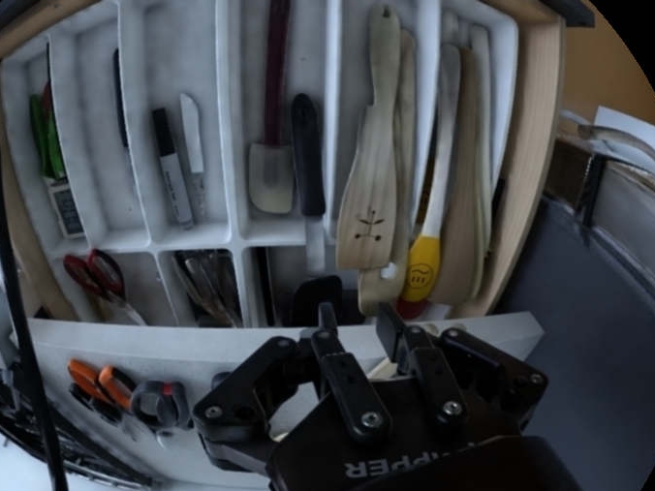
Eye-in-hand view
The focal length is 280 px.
The move that takes the tool tip to the dark red handled spatula @ (273,197), in its own frame, is 6 cm to the left, 7 cm up and 15 cm forward.
Moving straight along its axis, the tool tip reaches the level of the wooden spatula @ (361,243) after 12 cm.
The kitchen utensil @ (424,259) is located 17 cm from the end effector's fingertips.
Straight-line range from the fingertips to the wooden spoon @ (387,289): 15 cm.
The move that takes the tool tip to the dark handled utensil @ (308,152), in its own frame, is 3 cm to the left, 11 cm up and 12 cm forward.
The off-center distance of the point at (65,340) from the gripper centerline is 29 cm to the left.
